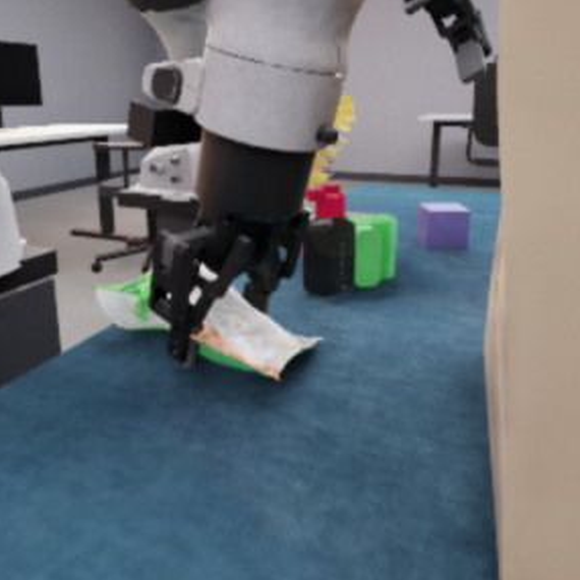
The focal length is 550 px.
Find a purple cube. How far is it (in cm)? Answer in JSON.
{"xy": [434, 224], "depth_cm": 67.5}
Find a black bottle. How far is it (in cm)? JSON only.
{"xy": [320, 233], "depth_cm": 50.6}
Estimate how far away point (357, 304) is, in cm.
50.6
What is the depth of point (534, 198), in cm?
18.3
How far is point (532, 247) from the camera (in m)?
0.185
